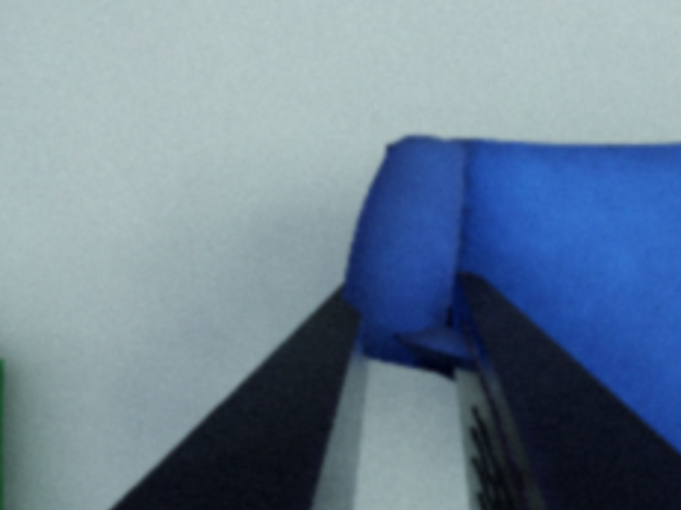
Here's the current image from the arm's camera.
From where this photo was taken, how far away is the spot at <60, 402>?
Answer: Estimated at 17.3cm.
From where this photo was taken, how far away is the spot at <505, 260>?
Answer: Estimated at 9.8cm.
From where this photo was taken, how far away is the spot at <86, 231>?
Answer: Estimated at 17.8cm.
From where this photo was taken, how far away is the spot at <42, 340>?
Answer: Estimated at 17.6cm.
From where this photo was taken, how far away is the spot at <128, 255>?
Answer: Estimated at 17.7cm.
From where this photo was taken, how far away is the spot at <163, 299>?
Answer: Estimated at 17.5cm.
